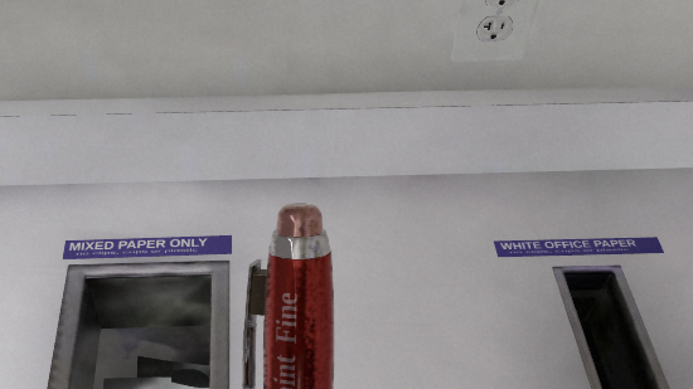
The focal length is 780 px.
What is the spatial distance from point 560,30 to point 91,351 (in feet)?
1.875

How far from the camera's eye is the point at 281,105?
32.03 inches

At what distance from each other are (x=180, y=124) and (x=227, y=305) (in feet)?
0.646

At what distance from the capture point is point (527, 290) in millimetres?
798

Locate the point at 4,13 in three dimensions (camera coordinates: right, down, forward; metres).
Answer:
(-0.320, -0.170, 0.717)

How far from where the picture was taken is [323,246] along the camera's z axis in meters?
0.134

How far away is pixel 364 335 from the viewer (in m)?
0.746

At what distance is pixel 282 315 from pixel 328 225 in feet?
2.308

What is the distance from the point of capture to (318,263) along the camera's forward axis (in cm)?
13.3

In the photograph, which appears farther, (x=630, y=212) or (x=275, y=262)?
(x=630, y=212)

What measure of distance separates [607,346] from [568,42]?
31.5 centimetres

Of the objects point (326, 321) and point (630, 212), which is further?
point (630, 212)

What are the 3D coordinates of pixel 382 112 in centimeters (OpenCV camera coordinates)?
(3.6, -8.4, 82.6)

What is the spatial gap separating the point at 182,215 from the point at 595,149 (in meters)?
0.461

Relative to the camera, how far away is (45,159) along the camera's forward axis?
2.699 ft

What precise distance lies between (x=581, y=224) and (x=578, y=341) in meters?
0.153

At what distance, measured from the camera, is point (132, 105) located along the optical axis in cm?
79.9

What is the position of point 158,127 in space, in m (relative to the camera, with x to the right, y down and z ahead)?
(-0.197, -0.069, 0.808)

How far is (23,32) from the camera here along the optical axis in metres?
0.734

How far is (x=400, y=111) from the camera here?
827 mm
